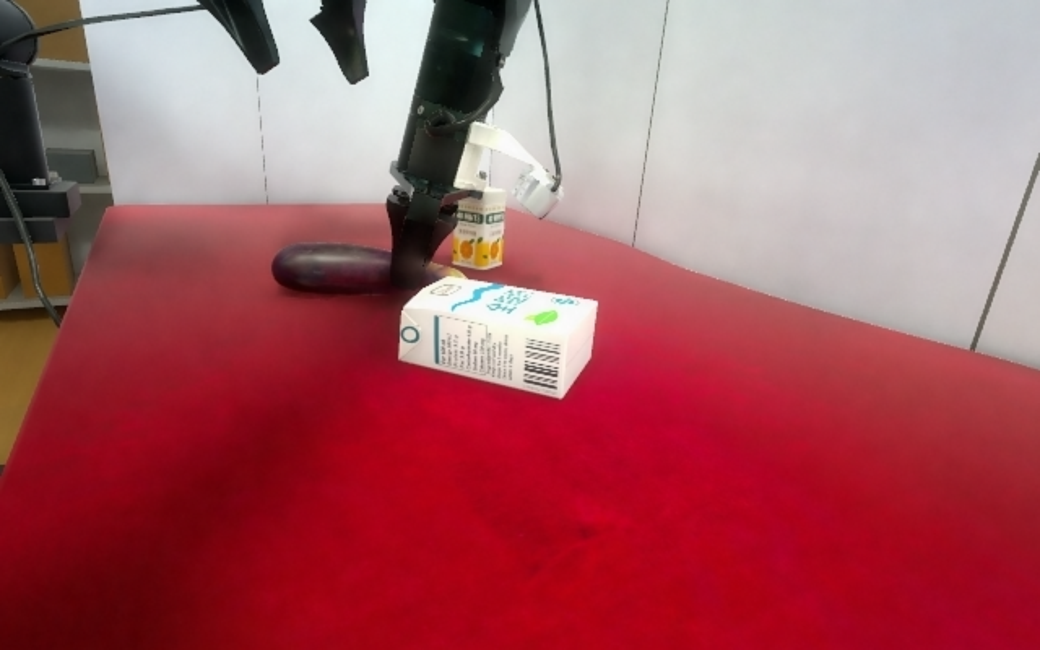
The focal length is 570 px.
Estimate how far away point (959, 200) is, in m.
0.46
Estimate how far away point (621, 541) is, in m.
0.21
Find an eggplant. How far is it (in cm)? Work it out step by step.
Pixel: (291, 268)
Opposite edges: (369, 247), (369, 294)
Size in pixels = 294 − 247 = 47 px
True size ≈ 3.9 cm
Distance from the camera = focal length × true size ÷ size in pixels = 570 × 3.9 ÷ 47 = 47.3 cm
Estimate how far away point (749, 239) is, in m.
0.63
